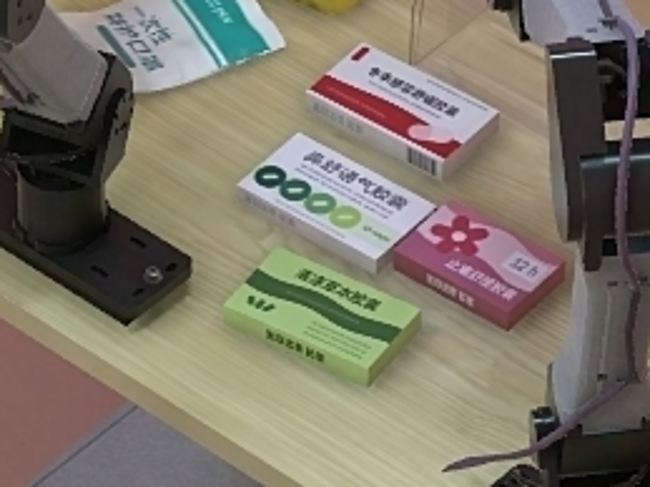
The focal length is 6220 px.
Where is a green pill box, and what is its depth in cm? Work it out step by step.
Location: (302, 297)
Edge pixels: (243, 281), (399, 351)
Size in the image = sqrt((399 - 243)^2 + (351 - 281)^2) = 171 px
True size ≈ 12.5 cm
Distance = focal length * true size / size in the image = 6220 * 12.5 / 171 = 454.7 cm
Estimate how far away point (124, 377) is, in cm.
438.3
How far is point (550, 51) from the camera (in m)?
3.95
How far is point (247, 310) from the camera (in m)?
4.40
